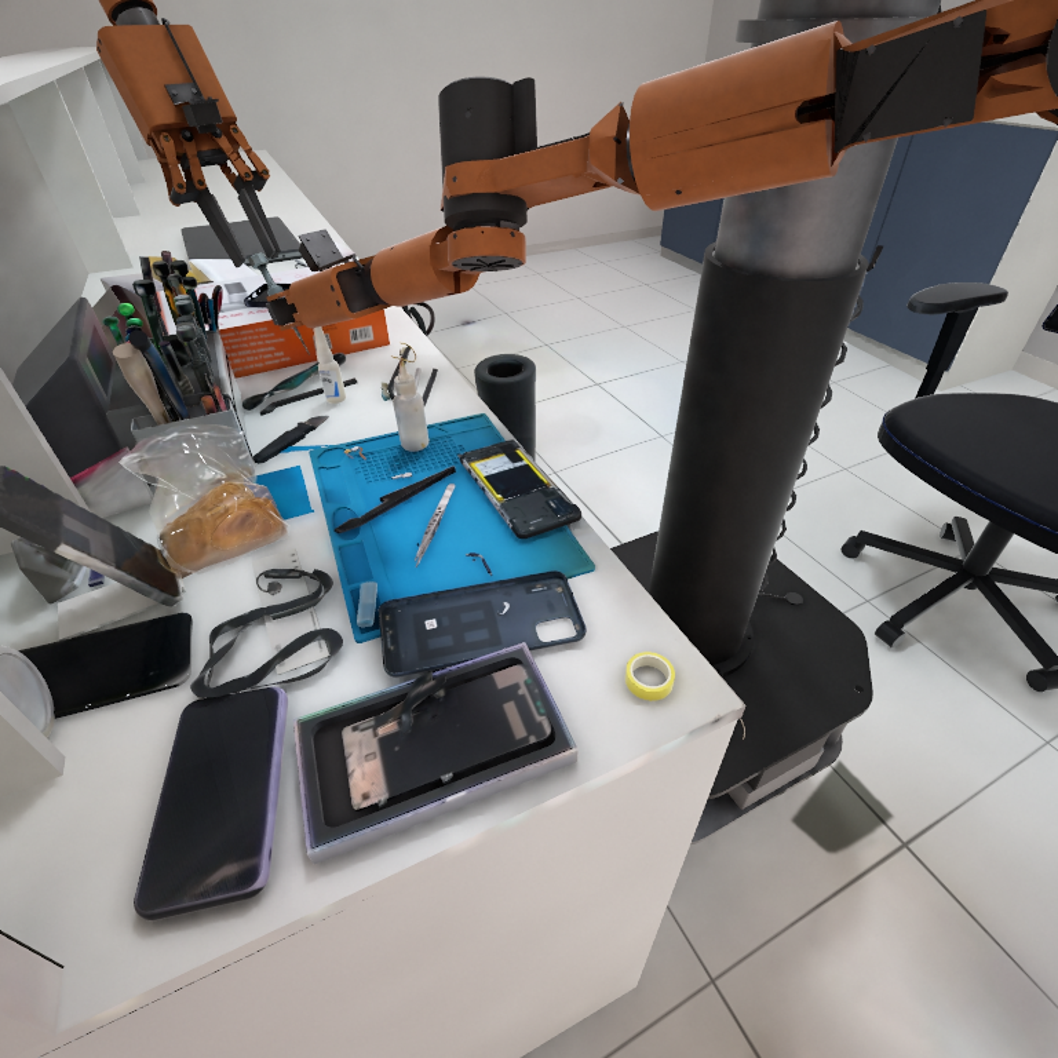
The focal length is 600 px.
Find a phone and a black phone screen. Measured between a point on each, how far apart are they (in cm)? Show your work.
Phone: pixel (194, 832), depth ≈ 37.4 cm
Black phone screen: pixel (97, 679), depth ≈ 47.1 cm
Difference in the image plane ≈ 14.9 cm
Depth difference = 47.1 - 37.4 = 9.7 cm
Distance = √(difference in the image plane² + depth difference²) = √(14.9² + 9.7²) = 17.8 cm
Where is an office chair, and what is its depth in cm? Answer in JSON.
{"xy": [963, 458], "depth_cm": 122.7}
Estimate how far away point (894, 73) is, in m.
0.25
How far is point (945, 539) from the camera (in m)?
1.75
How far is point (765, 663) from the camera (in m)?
0.93
